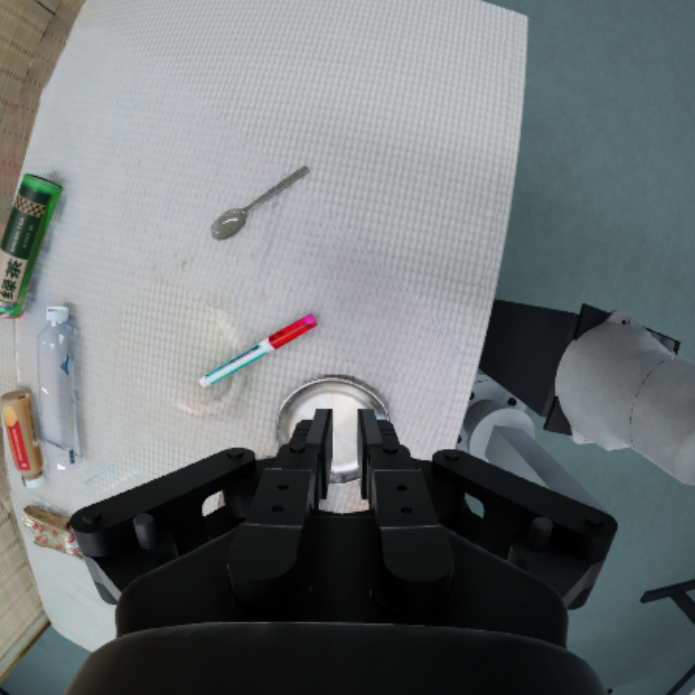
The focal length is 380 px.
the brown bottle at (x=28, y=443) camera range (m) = 0.44
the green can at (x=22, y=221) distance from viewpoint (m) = 0.36
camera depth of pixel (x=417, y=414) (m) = 0.45
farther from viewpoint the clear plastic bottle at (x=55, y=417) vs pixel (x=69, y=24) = pixel (x=69, y=24)
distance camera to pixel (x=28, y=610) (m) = 0.52
